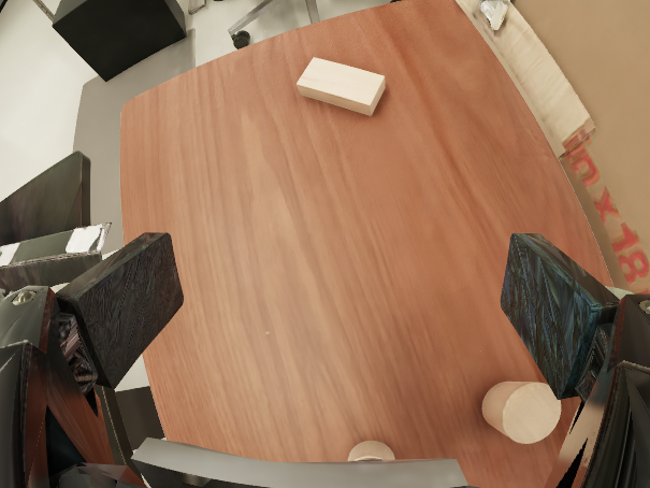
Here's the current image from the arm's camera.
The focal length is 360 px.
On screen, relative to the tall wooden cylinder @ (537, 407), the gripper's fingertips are higher.
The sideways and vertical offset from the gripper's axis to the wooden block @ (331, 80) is 2 cm left and 6 cm up.
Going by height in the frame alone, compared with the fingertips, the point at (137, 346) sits lower.
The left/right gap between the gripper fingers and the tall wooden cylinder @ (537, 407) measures 9 cm right.
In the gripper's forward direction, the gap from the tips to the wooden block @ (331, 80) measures 18 cm.
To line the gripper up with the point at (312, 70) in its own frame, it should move 3 cm left and 7 cm up.
